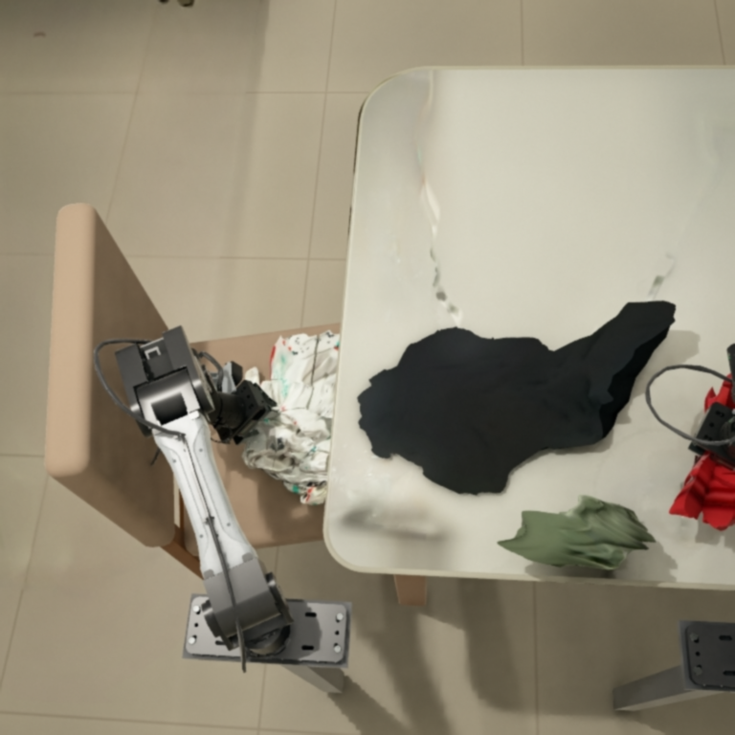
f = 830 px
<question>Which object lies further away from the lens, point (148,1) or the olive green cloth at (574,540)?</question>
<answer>point (148,1)</answer>
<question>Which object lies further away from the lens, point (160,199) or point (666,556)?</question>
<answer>point (160,199)</answer>
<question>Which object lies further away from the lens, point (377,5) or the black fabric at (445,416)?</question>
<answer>point (377,5)</answer>
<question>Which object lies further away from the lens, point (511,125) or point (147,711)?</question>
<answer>point (147,711)</answer>
